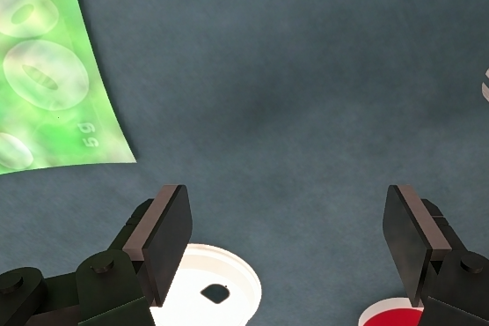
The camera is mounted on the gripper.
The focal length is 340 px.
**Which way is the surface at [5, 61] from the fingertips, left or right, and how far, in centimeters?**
left 12.1

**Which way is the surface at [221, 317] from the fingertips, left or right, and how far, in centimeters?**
left 4.3

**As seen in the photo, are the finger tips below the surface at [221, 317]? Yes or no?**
no

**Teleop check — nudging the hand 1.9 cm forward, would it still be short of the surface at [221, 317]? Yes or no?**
yes

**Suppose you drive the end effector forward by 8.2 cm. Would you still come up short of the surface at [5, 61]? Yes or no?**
no

